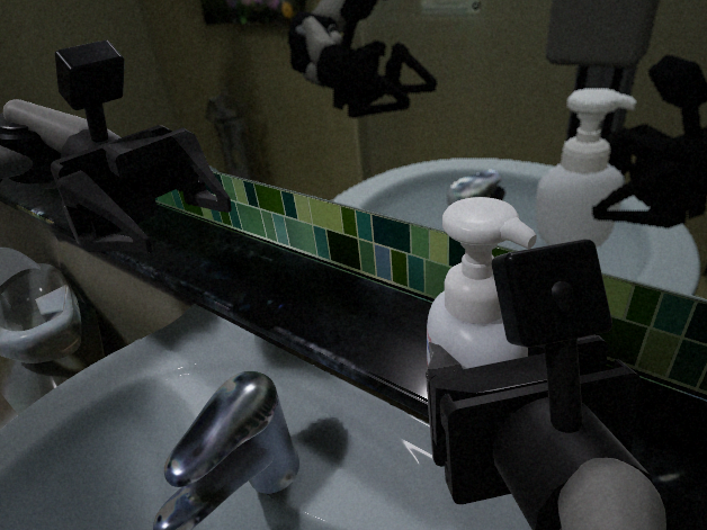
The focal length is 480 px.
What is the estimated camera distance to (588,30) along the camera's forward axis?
1.013 ft

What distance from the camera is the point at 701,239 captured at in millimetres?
331

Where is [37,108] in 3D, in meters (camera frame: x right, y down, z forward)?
(-0.275, -0.136, 0.421)

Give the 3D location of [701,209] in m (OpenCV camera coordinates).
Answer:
(0.234, -0.037, 0.322)

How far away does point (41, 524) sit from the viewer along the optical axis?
51.4 cm

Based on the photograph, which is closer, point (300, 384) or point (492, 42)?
point (492, 42)

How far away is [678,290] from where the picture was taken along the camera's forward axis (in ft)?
1.18

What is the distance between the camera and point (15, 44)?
31.96 inches

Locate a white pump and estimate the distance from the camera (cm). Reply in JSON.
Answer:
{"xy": [466, 287], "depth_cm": 29.7}

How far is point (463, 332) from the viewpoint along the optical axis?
0.31 m

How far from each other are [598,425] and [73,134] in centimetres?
44.9

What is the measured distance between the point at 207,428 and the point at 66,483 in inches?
11.24

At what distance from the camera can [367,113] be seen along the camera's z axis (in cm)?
44.7

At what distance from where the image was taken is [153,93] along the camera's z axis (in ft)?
2.10

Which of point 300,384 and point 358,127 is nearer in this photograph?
point 358,127

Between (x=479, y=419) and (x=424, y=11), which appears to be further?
(x=424, y=11)

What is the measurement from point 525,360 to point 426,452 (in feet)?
0.73

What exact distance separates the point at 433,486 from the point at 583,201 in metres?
0.27
